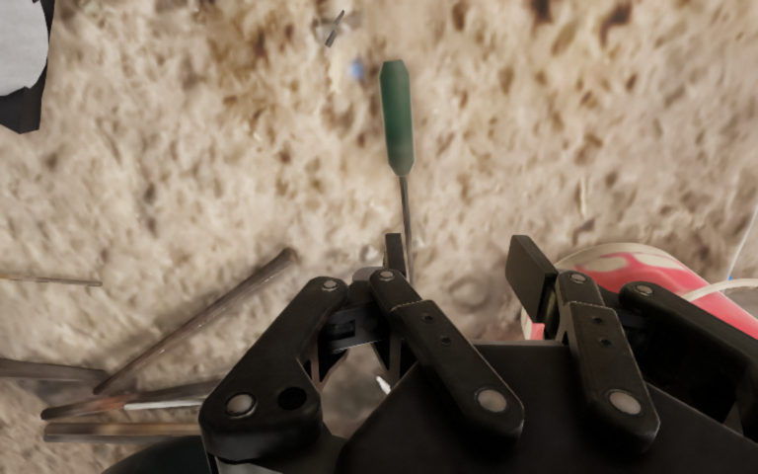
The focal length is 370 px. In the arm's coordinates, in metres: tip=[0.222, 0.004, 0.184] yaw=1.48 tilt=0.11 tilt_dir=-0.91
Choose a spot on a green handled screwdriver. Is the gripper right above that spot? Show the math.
Green handled screwdriver: at (394, 114)
Spot straight below the gripper: (432, 147)
Gap right in the image ~ -0.035 m
Gap up in the image ~ 0.032 m
Image right, in the arm's axes = (cos(yaw), sin(yaw)) = (cos(1.48), sin(1.48)) = (0.091, 0.996)
Image up, in the arm's axes = (-sin(yaw), cos(yaw)) = (-0.996, 0.091)
Move = gap right * image right + gap up * image up = -0.035 * (0.091, 0.996) + 0.032 * (-0.996, 0.091) = (-0.035, -0.032) m
Target = tip + move = (0.222, 0.004) + (-0.035, -0.032) = (0.187, -0.028) m
Length of the move = sqrt((-0.035)**2 + (-0.032)**2) = 0.047 m
Lined up (within 0.02 m)? 0.047 >= 0.02, so no
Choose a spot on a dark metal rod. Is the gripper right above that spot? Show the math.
Dark metal rod: at (250, 284)
Spot straight below the gripper: (432, 147)
Gap right in the image ~ -0.187 m
Gap up in the image ~ -0.154 m
Image right, in the arm's axes = (cos(yaw), sin(yaw)) = (cos(1.48), sin(1.48)) = (0.091, 0.996)
Image up, in the arm's axes = (-sin(yaw), cos(yaw)) = (-0.996, 0.091)
Move = gap right * image right + gap up * image up = -0.187 * (0.091, 0.996) + (-0.154) * (-0.996, 0.091) = (0.136, -0.200) m
Target = tip + move = (0.222, 0.004) + (0.136, -0.200) = (0.358, -0.196) m
Length of the move = sqrt(0.136**2 + (-0.200)**2) = 0.242 m
Lined up (within 0.02 m)? 0.242 >= 0.02, so no
